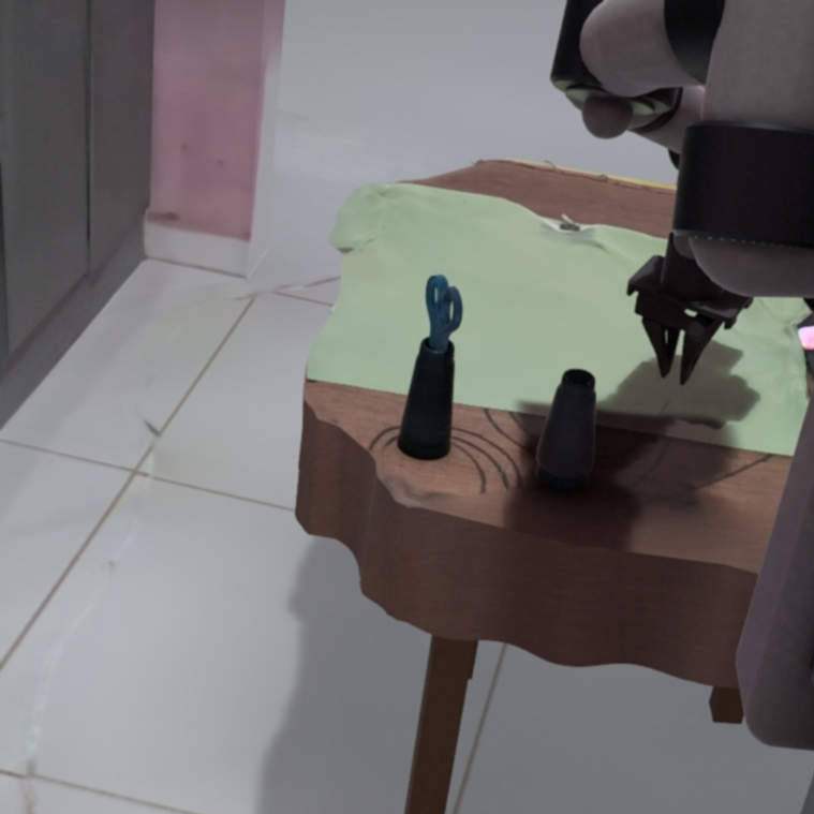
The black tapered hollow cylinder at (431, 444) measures 0.04m across.
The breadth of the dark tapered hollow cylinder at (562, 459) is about 0.04m.
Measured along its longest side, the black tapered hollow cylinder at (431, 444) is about 0.11m.
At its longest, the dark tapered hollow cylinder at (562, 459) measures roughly 0.11m.
